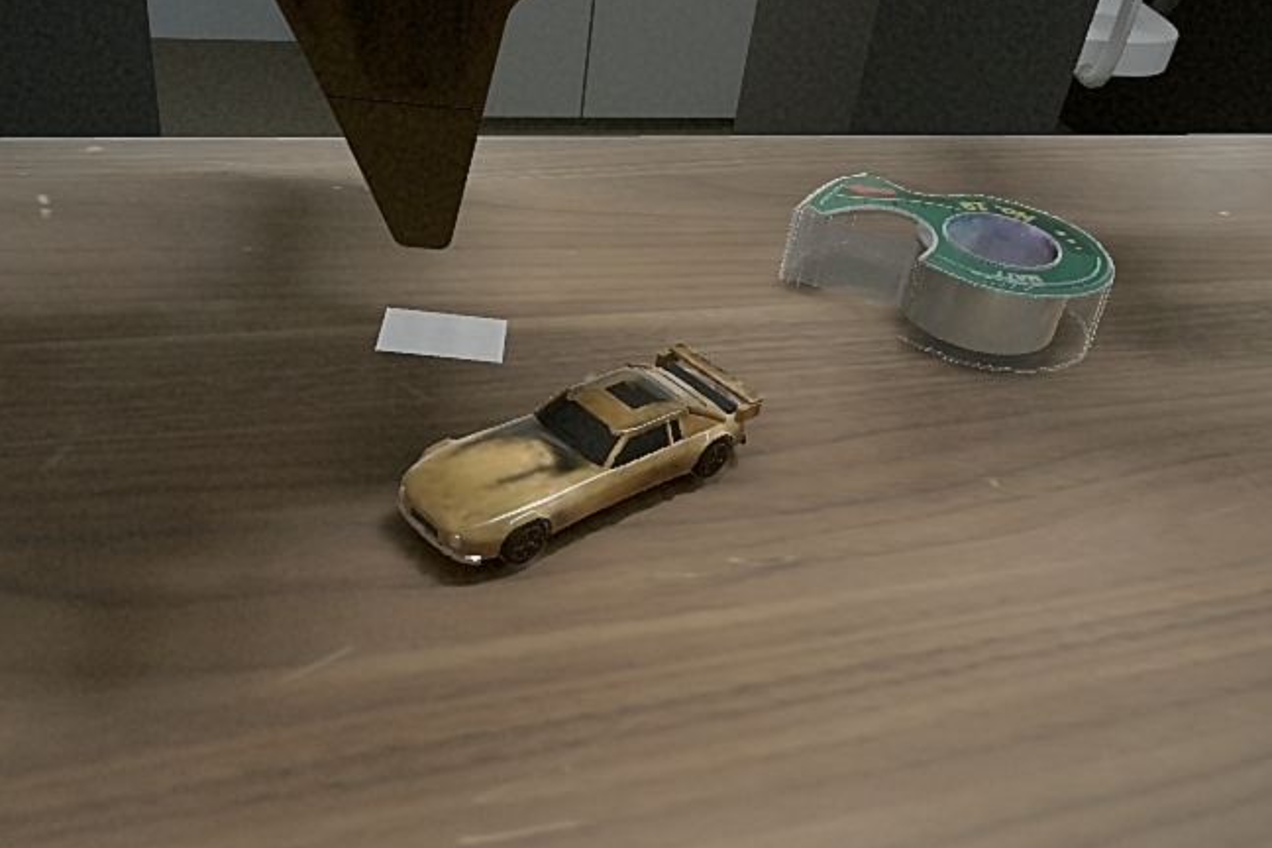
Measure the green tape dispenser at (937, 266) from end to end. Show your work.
True span ≈ 8.1 cm
Endpoints: (792, 217), (1098, 320)
Span in the image = √((1098 − 792)² + (320 − 217)²) = 323 px
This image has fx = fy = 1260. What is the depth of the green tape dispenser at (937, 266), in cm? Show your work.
Distance from the camera = focal length × true span ÷ span in the image = 1260 × 8.1 ÷ 323 = 31.6 cm
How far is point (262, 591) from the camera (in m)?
0.222
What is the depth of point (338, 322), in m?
0.294
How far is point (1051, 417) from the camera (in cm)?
30.4
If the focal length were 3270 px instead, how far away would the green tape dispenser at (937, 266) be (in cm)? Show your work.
Distance from the camera = focal length × true span ÷ span in the image = 3270 × 8.1 ÷ 323 = 82.0 cm
